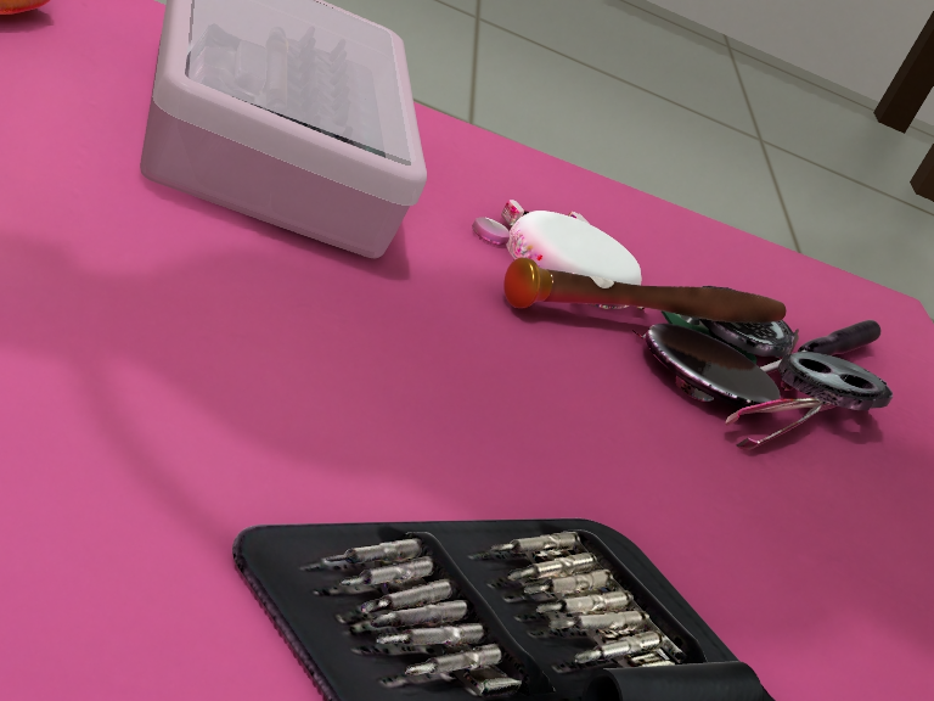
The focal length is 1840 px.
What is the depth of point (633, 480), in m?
0.45
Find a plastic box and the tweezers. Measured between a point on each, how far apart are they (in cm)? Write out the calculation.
Plastic box: pixel (234, 170), depth ≈ 47.6 cm
Tweezers: pixel (805, 403), depth ≈ 51.2 cm
Difference in the image plane ≈ 16.9 cm
Depth difference = 51.2 - 47.6 = 3.6 cm
Straight-line distance = √(difference in the image plane² + depth difference²) = √(16.9² + 3.6²) = 17.3 cm
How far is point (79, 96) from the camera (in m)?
0.51
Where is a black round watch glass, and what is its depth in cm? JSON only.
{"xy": [744, 391], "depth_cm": 50.1}
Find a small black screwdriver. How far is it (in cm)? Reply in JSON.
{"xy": [851, 340], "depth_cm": 56.7}
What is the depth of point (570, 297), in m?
0.51
